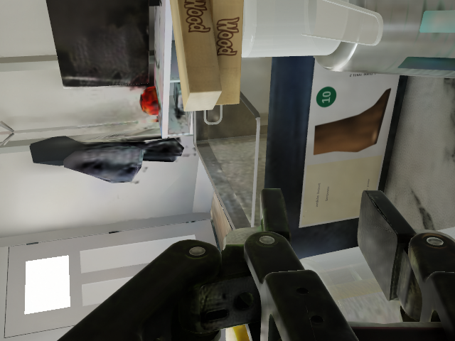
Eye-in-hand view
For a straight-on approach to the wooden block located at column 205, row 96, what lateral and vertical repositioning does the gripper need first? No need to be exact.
4 cm left, 3 cm up
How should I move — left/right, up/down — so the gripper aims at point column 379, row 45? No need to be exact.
4 cm right, 5 cm up
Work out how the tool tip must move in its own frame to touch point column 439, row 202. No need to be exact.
13 cm right, 7 cm down, 17 cm forward
